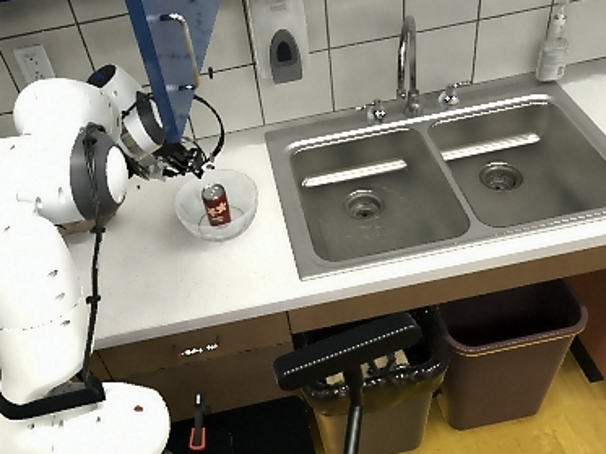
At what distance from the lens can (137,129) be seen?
1.09 m

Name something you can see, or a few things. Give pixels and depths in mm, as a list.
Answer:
- faucet spout (403, 39): 1445 mm

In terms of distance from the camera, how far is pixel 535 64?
1.83m

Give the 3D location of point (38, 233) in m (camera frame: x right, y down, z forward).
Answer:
(-0.291, 0.007, 0.684)

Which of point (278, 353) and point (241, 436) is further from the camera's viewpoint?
point (278, 353)

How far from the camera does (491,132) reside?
70.78 inches

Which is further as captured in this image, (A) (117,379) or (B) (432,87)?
(B) (432,87)

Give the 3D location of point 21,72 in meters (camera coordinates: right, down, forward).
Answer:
(-0.701, -0.385, 1.538)

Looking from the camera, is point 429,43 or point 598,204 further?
point 429,43

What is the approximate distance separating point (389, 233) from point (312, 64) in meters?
0.49

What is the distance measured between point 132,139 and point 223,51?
0.61m

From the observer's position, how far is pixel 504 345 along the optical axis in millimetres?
1659

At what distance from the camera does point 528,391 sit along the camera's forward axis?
191.0cm

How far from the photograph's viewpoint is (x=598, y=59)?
1.87 meters

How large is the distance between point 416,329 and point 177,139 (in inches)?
15.23

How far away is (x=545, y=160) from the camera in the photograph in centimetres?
177.2

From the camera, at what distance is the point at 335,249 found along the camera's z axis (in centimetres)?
161.5

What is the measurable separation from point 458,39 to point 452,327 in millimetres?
866
